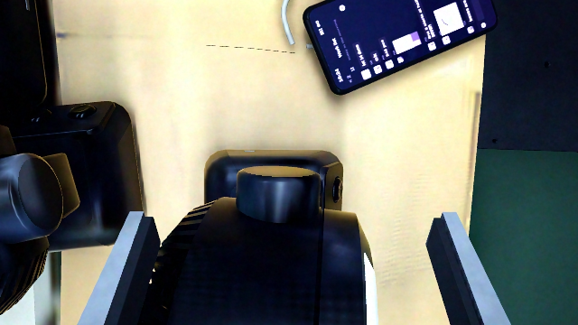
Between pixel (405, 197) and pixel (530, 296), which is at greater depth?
pixel (530, 296)

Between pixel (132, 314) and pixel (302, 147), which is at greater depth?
pixel (302, 147)

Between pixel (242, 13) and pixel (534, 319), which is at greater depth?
pixel (534, 319)

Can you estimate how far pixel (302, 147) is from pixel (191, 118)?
104 mm

